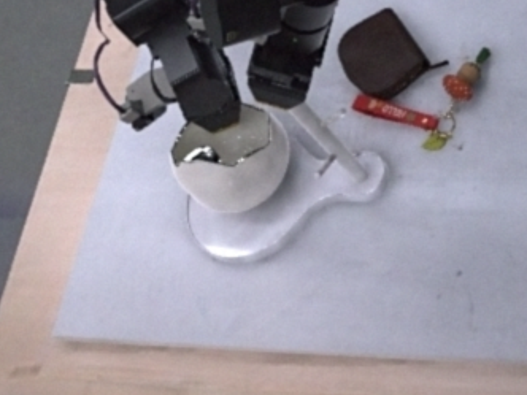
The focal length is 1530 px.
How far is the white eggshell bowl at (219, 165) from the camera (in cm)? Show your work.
True span ≈ 13.6 cm
Opposite edges: (176, 180), (288, 141)
Apparent span = sqrt((288 - 176)^2 + (180 - 141)^2) = 119 px
Depth = focal length * true span / apparent span = 1530 * 13.6 / 119 = 174.9 cm
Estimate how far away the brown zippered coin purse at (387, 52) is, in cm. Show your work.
True span ≈ 9.0 cm
Opposite edges: (347, 77), (412, 37)
Apparent span = sqrt((412 - 347)^2 + (77 - 37)^2) = 76 px
Depth = focal length * true span / apparent span = 1530 * 9.0 / 76 = 181.2 cm
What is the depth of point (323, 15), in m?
1.395
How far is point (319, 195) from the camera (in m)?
1.746
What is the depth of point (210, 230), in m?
1.797
